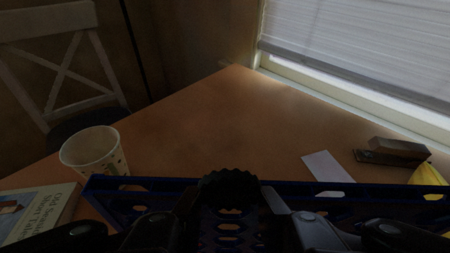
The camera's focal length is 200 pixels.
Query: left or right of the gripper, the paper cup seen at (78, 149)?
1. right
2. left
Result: 2.
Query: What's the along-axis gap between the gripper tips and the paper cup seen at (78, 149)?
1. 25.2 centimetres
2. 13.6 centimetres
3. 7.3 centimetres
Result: 1.
